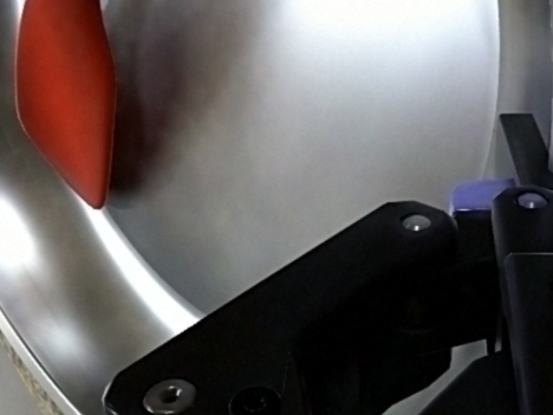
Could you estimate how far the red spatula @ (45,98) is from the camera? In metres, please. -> 0.308 metres
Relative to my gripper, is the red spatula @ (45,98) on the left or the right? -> Left
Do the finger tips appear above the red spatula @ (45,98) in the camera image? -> No
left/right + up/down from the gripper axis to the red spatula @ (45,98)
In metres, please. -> Left by 0.159 metres and down by 0.040 metres
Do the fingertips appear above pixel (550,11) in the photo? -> No
